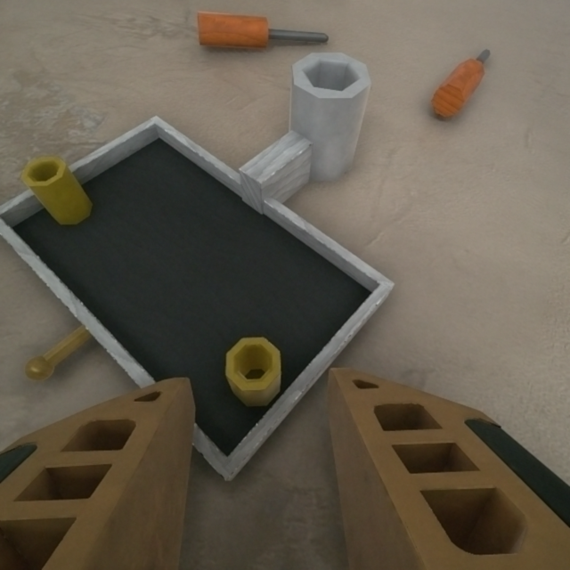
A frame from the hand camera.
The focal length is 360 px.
Q1. What's the hand-relative offset to the white-framed black tray at <223, 255>?
A1. left by 13 mm, then up by 11 mm, then forward by 61 mm

Q2. tool tip to the pin at <229, 25>, distance please
A2. roughly 209 mm

Q3. What is the full left/right, up/down, forward/back move of the jaws toward the spot at <41, 52>?
A3. left by 127 mm, then up by 85 mm, then forward by 195 mm

Q4. Are you pointing at the spot at <398, 142> closely enough that the miss is under 40 mm?
A4. no

Q5. What's the remaining forward stroke to the spot at <398, 142>?
A5. roughly 123 mm

Q6. Straight-line distance, gripper fingertips to the spot at <252, 83>?
A6. roughly 181 mm

